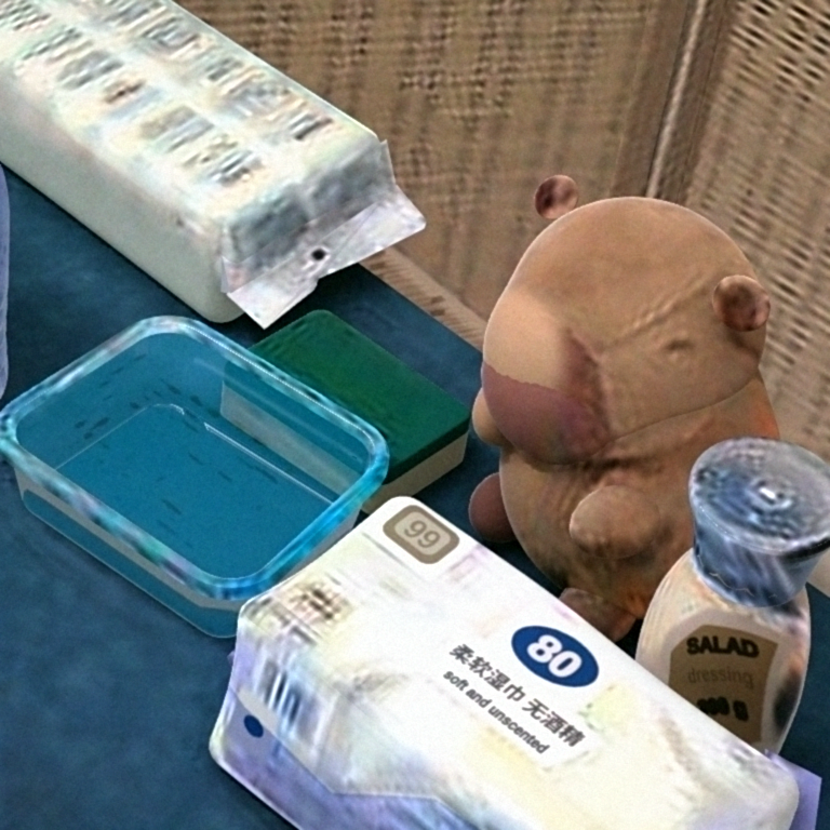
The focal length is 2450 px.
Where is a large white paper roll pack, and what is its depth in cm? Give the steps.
Location: (157, 163)
Endpoints: (122, 253), (251, 53)
Span in the image = √((251 − 122)² + (253 − 53)²) = 238 px
True span ≈ 12.1 cm
Distance = focal length × true span / span in the image = 2450 × 12.1 / 238 = 124.6 cm
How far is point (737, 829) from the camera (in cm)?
87.6
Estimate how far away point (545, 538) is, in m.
1.02
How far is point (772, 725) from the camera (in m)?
0.95
